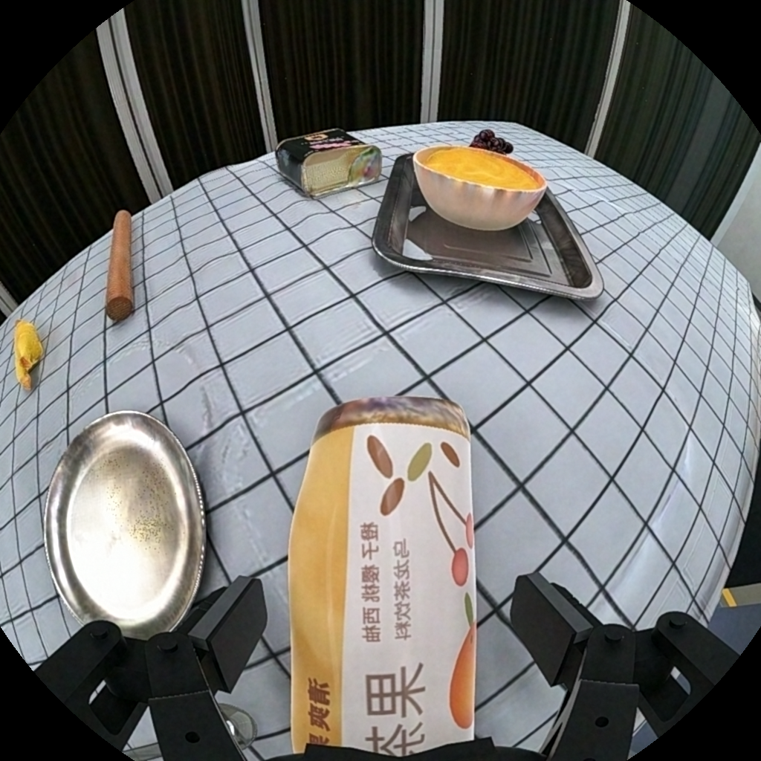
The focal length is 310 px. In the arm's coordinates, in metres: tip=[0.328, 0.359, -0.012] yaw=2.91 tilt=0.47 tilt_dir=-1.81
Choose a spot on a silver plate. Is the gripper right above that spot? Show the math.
Silver plate: pixel (99, 502)
Where the gripper would land: (387, 589)
Gap right in the picture ≈ -0.171 m
Gap up in the picture ≈ 0.019 m
Picture right, in the arm's axes = (cos(yaw), sin(yaw)) = (cos(2.91), sin(2.91)) = (-0.973, 0.230)
Picture up, in the arm's axes = (-sin(yaw), cos(yaw)) = (-0.230, -0.973)
Move = gap right × picture right + gap up × picture up = -0.171 × (-0.973, 0.230) + 0.019 × (-0.230, -0.973) = (0.162, -0.058) m
Goal = tip + move = (0.328, 0.359) + (0.162, -0.058) = (0.490, 0.301) m
Length of the move = √(0.162² + (-0.058)²) = 0.172 m
Lined up (within 0.02 m)? 0.172 ≥ 0.02, so no
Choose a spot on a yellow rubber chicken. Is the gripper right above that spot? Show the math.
Yellow rubber chicken: pixel (27, 349)
Where the gripper would land: (387, 589)
Gap right in the picture ≈ -0.339 m
Gap up in the picture ≈ 0.125 m
Picture right, in the arm's axes = (cos(yaw), sin(yaw)) = (cos(2.91), sin(2.91)) = (-0.973, 0.230)
Picture up, in the arm's axes = (-sin(yaw), cos(yaw)) = (-0.230, -0.973)
Move = gap right × picture right + gap up × picture up = -0.339 × (-0.973, 0.230) + 0.125 × (-0.230, -0.973) = (0.301, -0.200) m
Goal = tip + move = (0.328, 0.359) + (0.301, -0.200) = (0.629, 0.159) m
Length of the move = √(0.301² + (-0.200)²) = 0.361 m
Lined up (within 0.02 m)? 0.361 ≥ 0.02, so no
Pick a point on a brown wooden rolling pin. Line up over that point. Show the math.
Brown wooden rolling pin: pixel (116, 279)
Where the gripper would land: (387, 589)
Gap right in the picture ≈ -0.230 m
Gap up in the picture ≈ 0.191 m
Picture right, in the arm's axes = (cos(yaw), sin(yaw)) = (cos(2.91), sin(2.91)) = (-0.973, 0.230)
Picture up, in the arm's axes = (-sin(yaw), cos(yaw)) = (-0.230, -0.973)
Move = gap right × picture right + gap up × picture up = -0.230 × (-0.973, 0.230) + 0.191 × (-0.230, -0.973) = (0.180, -0.239) m
Goal = tip + move = (0.328, 0.359) + (0.180, -0.239) = (0.508, 0.120) m
Length of the move = √(0.180² + (-0.239)²) = 0.299 m
Lined up already (within 0.02 m)? 0.299 ≥ 0.02, so no
